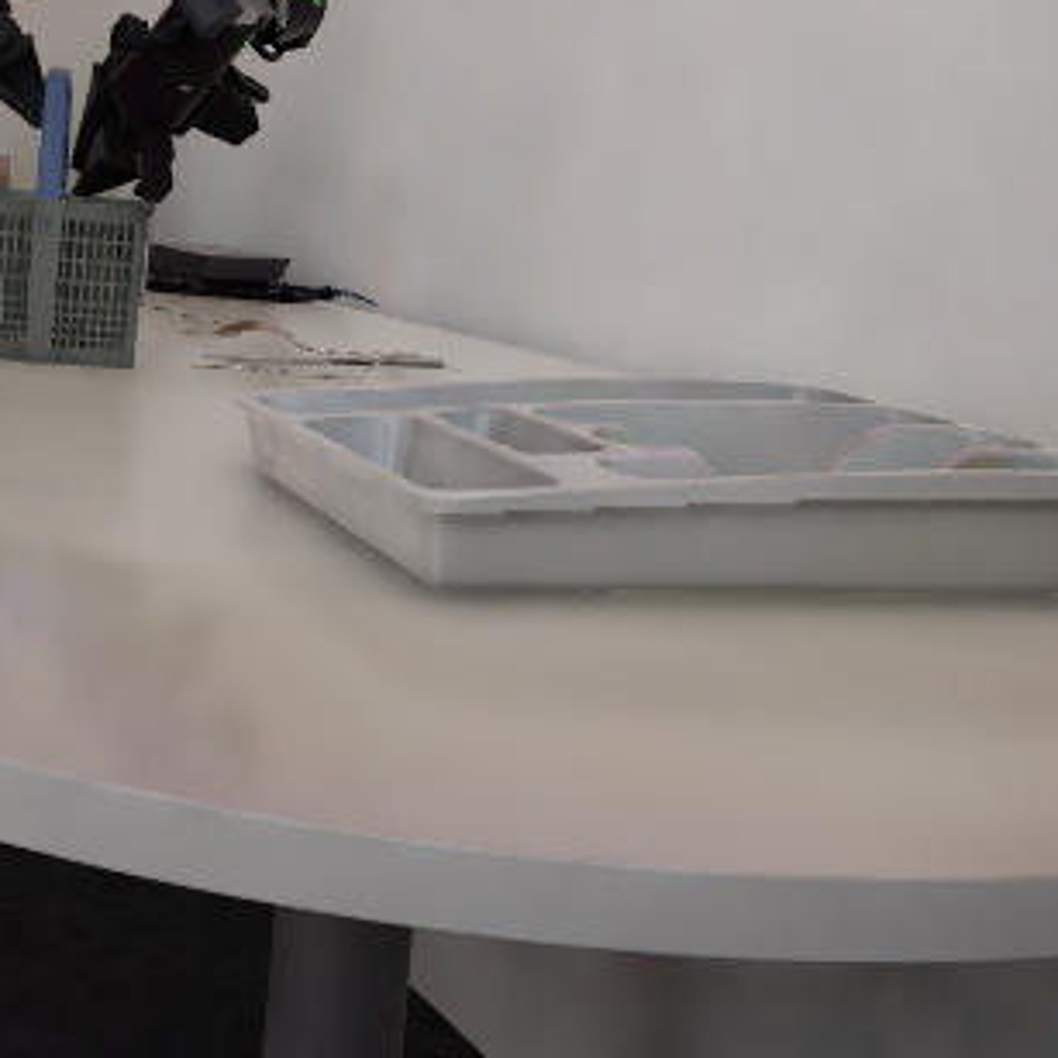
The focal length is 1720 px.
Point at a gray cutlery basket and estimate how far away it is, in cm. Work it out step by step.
Pixel: (80, 253)
Endpoints: (32, 361), (61, 66)
Span in pixels = sqrt((61 - 32)^2 + (361 - 66)^2) = 296 px
Physical span: about 21.7 cm
Depth = focal length * physical span / span in pixels = 1720 * 21.7 / 296 = 126.1 cm
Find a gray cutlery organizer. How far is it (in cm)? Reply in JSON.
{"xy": [456, 501], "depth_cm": 63.4}
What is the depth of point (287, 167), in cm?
232.0
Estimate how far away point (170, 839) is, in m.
0.417
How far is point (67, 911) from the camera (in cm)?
205.7
